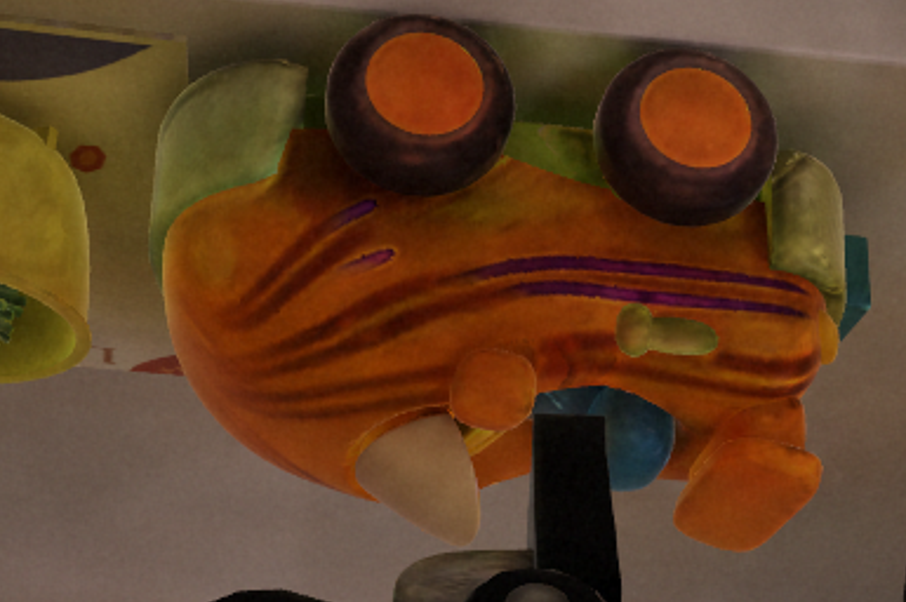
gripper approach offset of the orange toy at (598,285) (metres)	0.097
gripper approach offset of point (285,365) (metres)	0.085
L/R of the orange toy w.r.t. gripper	left
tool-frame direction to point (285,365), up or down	down
